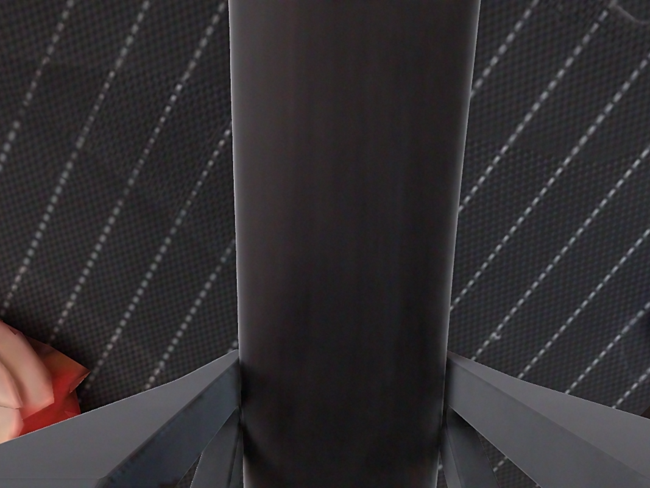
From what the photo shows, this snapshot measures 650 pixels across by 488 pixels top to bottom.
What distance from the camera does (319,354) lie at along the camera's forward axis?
9.9 centimetres

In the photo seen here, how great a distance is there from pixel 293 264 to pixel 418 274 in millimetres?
23

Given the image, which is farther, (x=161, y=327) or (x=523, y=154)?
(x=161, y=327)

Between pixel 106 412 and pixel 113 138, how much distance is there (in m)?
0.125

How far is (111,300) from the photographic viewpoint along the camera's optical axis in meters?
0.193

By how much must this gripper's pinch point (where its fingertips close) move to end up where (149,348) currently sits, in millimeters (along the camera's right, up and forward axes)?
(-71, -9, 74)

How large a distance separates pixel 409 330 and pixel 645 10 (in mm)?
134

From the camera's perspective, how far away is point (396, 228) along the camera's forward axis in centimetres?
9.2

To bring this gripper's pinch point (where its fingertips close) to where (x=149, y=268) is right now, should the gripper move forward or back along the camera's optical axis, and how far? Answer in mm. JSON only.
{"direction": "forward", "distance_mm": 63}

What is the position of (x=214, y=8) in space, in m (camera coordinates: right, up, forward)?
(-0.034, 0.072, 0.160)

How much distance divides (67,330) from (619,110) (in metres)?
0.209

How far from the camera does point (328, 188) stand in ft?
0.292

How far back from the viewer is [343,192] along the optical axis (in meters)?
0.089

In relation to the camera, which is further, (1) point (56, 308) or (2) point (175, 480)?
(1) point (56, 308)

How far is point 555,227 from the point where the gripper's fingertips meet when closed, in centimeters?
10.3

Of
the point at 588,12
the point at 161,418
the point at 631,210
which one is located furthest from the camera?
the point at 631,210

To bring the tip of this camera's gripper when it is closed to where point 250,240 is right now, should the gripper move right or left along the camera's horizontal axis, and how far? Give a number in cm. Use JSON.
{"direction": "left", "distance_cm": 1.8}

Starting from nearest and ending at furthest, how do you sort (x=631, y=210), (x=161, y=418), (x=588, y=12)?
(x=161, y=418) < (x=588, y=12) < (x=631, y=210)

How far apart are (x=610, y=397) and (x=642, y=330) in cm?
3.0

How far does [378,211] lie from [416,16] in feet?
0.103

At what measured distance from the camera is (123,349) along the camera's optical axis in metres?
0.200

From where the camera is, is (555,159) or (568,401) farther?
(555,159)

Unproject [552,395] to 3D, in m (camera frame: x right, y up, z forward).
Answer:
(0.035, -0.023, 0.080)

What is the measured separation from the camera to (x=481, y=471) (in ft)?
0.341

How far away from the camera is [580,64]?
0.165 meters

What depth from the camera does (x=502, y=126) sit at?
0.172 metres

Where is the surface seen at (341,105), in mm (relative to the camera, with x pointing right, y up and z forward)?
(3, 22, 84)
